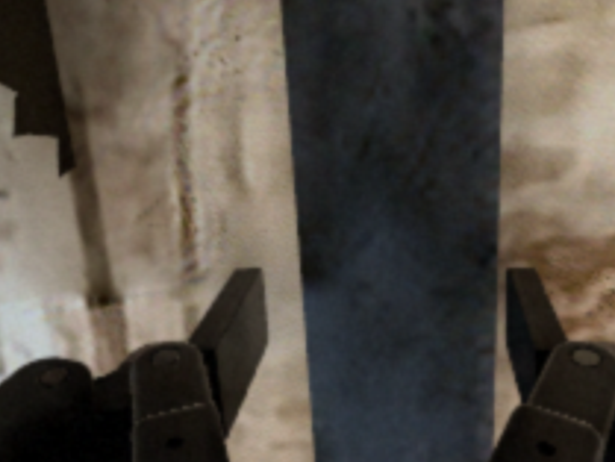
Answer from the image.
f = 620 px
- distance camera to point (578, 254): 0.156 metres
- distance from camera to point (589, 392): 0.096 metres
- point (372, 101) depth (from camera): 0.147 metres
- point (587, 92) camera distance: 0.140 metres
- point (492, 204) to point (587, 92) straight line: 0.036 metres
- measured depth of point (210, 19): 0.149 metres
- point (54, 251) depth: 0.182 metres
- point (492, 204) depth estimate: 0.153 metres
